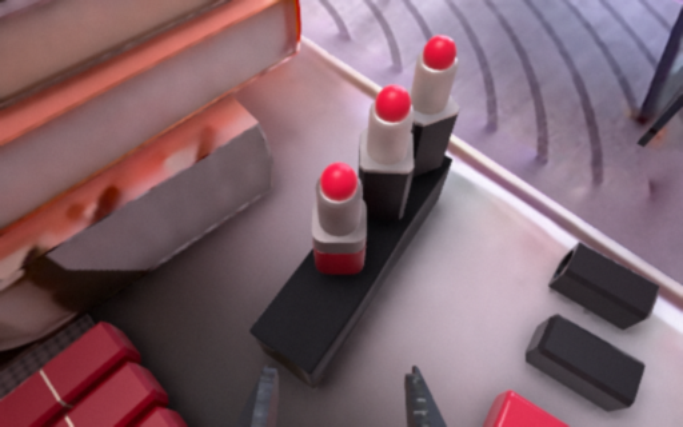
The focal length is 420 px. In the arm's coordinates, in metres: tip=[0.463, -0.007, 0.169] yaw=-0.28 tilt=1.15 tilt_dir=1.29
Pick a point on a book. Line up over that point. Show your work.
Book: pixel (231, 152)
Spot straight below the gripper: (341, 405)
Offset right in the picture ≈ -0.052 m
Offset up in the picture ≈ 0.104 m
Picture right, in the arm's axes = (cos(yaw), sin(yaw)) = (cos(-0.28), sin(-0.28)) = (0.961, -0.276)
Picture up, in the arm's axes = (-sin(yaw), cos(yaw)) = (0.276, 0.961)
Move = offset right * picture right + offset up * picture up = -0.052 * (0.961, -0.276) + 0.104 * (0.276, 0.961) = (-0.021, 0.114) m
New position = tip + move = (0.463, -0.007) + (-0.021, 0.114) = (0.442, 0.107) m
Length of the move = sqrt((-0.021)^2 + 0.114^2) = 0.116 m
Already lined up (within 0.02 m)? 0.116 >= 0.02, so no
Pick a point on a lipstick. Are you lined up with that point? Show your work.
Lipstick: pixel (375, 152)
Spot straight below the gripper: (341, 405)
Offset right in the picture ≈ 0.013 m
Offset up in the picture ≈ 0.075 m
Picture right, in the arm's axes = (cos(yaw), sin(yaw)) = (cos(-0.28), sin(-0.28)) = (0.961, -0.276)
Picture up, in the arm's axes = (-sin(yaw), cos(yaw)) = (0.276, 0.961)
Move = offset right * picture right + offset up * picture up = 0.013 * (0.961, -0.276) + 0.075 * (0.276, 0.961) = (0.033, 0.068) m
New position = tip + move = (0.463, -0.007) + (0.033, 0.068) = (0.496, 0.061) m
Length of the move = sqrt(0.033^2 + 0.068^2) = 0.076 m
Lined up (within 0.02 m)? 0.076 >= 0.02, so no
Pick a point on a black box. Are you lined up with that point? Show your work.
Black box: pixel (322, 303)
Spot straight below the gripper: (341, 405)
Offset right in the picture ≈ -0.007 m
Offset up in the picture ≈ 0.033 m
Picture right, in the arm's axes = (cos(yaw), sin(yaw)) = (cos(-0.28), sin(-0.28)) = (0.961, -0.276)
Picture up, in the arm's axes = (-sin(yaw), cos(yaw)) = (0.276, 0.961)
Move = offset right * picture right + offset up * picture up = -0.007 * (0.961, -0.276) + 0.033 * (0.276, 0.961) = (0.002, 0.034) m
New position = tip + move = (0.463, -0.007) + (0.002, 0.034) = (0.465, 0.027) m
Length of the move = sqrt(0.002^2 + 0.034^2) = 0.034 m
Lined up (within 0.02 m)? 0.034 >= 0.02, so no
